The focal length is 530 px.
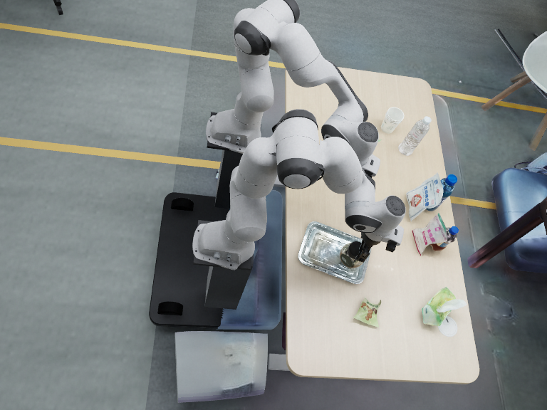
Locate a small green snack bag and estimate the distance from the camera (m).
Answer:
(362, 314), 1.873 m

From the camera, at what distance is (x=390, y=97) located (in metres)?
2.420

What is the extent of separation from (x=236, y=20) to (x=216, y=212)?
1.274 m

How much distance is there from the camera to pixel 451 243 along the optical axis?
2106mm

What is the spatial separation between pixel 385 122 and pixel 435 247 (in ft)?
1.905

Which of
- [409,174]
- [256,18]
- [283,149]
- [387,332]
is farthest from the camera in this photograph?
[409,174]

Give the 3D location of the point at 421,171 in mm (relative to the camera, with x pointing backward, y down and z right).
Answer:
(-2250, -143, 625)

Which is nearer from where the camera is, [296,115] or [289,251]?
[296,115]

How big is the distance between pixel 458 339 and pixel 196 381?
1086mm

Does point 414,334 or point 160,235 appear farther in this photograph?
point 160,235

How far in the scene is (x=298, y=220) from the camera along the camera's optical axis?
6.666 ft

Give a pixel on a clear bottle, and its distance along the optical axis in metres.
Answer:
(414, 139), 2.173 metres

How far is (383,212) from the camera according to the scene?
5.262 ft

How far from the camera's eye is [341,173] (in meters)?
1.384

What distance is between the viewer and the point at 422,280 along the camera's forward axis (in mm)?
2006

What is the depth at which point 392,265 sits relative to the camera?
2.013 m

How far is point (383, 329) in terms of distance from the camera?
6.179ft

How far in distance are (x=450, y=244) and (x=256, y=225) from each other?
3.056 feet

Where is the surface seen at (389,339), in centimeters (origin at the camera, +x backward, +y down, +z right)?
(-187.1, 47.2, 40.7)
